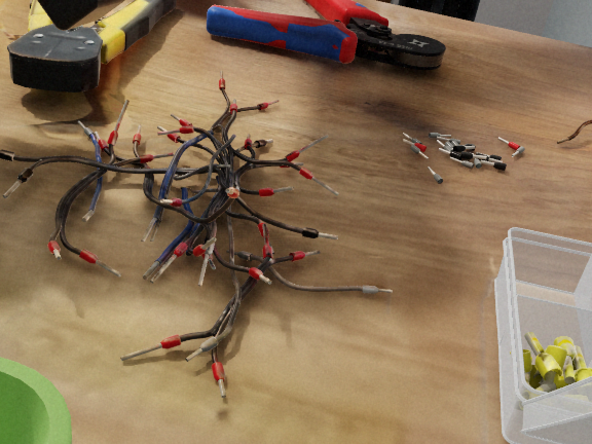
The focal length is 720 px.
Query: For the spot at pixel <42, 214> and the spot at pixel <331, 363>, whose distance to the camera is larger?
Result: It's the spot at pixel <42, 214>.
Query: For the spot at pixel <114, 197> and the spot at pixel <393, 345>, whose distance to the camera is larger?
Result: It's the spot at pixel <114, 197>.
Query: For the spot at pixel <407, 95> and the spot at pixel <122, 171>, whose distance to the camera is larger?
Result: It's the spot at pixel <407, 95>.
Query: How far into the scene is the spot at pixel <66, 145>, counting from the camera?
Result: 37.2 centimeters.
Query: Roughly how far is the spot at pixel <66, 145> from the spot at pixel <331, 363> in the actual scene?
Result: Around 19.1 centimeters.
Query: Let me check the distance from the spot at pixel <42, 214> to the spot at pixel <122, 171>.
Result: Looks like 4.5 centimeters.
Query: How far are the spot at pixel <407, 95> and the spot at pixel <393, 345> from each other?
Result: Best guess: 25.1 centimeters.
